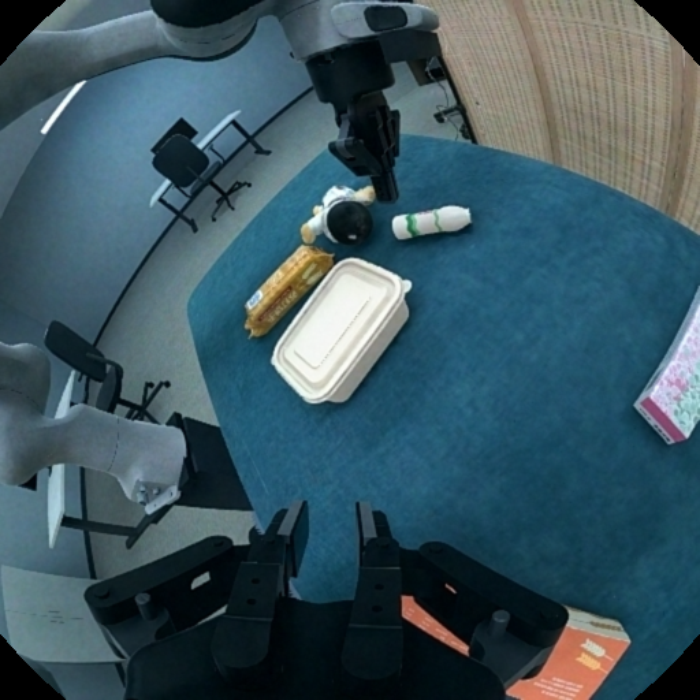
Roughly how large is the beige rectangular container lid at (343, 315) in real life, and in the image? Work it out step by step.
True size ≈ 18.3 cm
Opposite edges: (291, 386), (380, 267)
Size in pixels = √((380 - 291)² + (386 - 267)²) = 149 px
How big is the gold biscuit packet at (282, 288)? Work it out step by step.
True size ≈ 19.8 cm
Opposite edges: (244, 327), (322, 250)
Size in pixels = √((322 - 244)² + (327 - 250)²) = 110 px
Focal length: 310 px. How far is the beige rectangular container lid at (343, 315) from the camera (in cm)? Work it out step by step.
Depth = focal length × true size / size in pixels = 310 × 18.3 / 149 = 38.1 cm
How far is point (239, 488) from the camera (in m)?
0.610
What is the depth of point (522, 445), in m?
0.265
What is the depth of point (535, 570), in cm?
20.4
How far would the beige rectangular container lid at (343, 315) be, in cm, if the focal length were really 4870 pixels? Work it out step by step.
Depth = focal length × true size / size in pixels = 4870 × 18.3 / 149 = 598.1 cm
